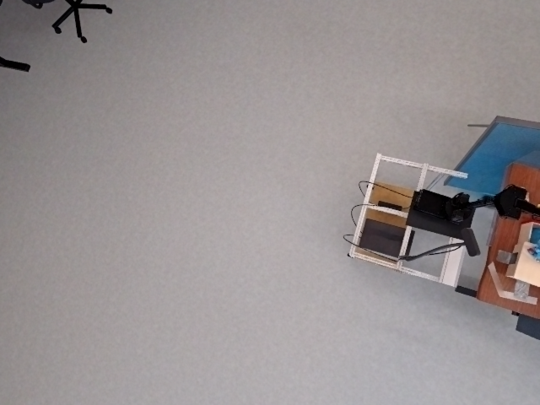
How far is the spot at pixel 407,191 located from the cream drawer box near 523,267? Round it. About 0.8 meters.
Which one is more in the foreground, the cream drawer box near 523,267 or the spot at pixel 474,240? The spot at pixel 474,240.
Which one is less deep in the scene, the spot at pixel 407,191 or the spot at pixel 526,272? The spot at pixel 526,272.
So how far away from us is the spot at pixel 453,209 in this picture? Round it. About 1.4 meters.
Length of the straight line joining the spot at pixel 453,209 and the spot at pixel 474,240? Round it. About 0.3 meters.
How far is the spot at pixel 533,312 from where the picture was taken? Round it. About 1.3 meters.
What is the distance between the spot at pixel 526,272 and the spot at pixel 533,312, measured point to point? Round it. About 0.2 meters.
